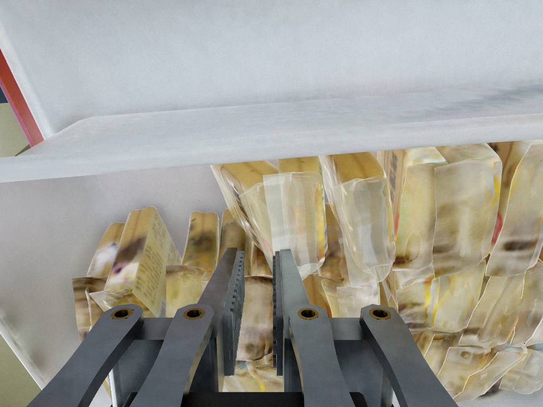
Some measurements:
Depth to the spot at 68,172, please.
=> Around 0.133 metres.
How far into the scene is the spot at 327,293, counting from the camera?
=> Roughly 0.191 metres.
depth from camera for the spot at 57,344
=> It's roughly 0.208 metres from the lens.
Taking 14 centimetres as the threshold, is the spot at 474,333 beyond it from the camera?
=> Yes.
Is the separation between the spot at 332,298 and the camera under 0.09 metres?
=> No.
